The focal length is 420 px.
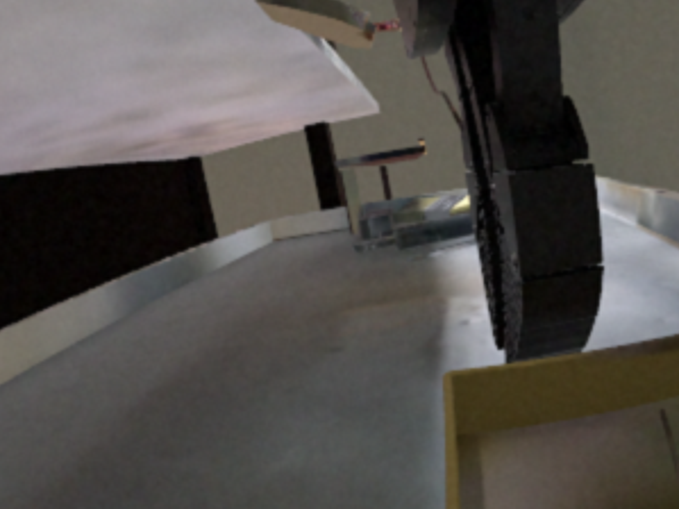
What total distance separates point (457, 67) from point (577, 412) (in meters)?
0.119

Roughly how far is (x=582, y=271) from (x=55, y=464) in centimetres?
20.1

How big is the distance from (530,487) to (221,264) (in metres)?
0.495

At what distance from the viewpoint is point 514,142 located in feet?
0.349

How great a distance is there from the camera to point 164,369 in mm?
216

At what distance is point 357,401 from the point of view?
153 mm

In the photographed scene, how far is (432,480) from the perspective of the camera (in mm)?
102

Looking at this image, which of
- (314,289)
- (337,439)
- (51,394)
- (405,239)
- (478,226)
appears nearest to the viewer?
(337,439)

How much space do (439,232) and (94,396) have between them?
12.93 inches

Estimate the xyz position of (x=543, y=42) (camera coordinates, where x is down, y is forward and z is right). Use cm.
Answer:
(-5.6, 9.2, 5.4)

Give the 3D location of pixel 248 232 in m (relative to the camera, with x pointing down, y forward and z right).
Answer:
(-0.032, 0.612, -0.134)

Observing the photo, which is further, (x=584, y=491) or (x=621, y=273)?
(x=621, y=273)

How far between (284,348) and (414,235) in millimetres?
220

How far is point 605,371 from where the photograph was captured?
98 millimetres

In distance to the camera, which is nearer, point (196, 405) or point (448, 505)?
point (448, 505)

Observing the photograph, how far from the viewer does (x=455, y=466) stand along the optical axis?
0.071m

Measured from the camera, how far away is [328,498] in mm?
102

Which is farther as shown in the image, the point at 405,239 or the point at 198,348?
the point at 405,239

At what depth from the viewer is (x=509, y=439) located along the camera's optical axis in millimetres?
102

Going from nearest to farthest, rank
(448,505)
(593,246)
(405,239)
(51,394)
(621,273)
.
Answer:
1. (448,505)
2. (593,246)
3. (51,394)
4. (621,273)
5. (405,239)

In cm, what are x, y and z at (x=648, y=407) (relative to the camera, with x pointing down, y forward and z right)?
(4.4, 9.5, 9.2)

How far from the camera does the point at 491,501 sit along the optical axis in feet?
0.269

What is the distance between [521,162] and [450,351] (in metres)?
0.101
